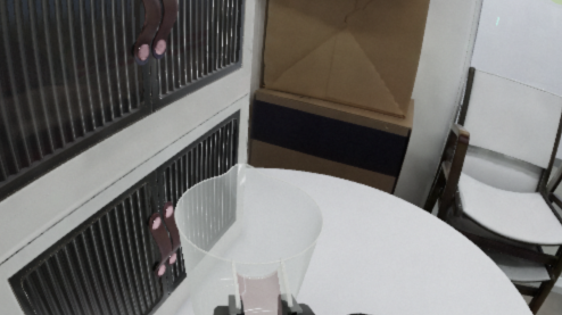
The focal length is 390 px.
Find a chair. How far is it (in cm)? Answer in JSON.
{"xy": [530, 134], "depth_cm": 122.2}
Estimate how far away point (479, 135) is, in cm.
131.9
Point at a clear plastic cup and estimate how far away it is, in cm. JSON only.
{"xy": [242, 240], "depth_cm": 26.7}
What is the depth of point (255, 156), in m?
1.46
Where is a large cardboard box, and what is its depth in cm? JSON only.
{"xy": [317, 47], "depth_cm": 123.1}
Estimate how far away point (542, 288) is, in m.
1.01
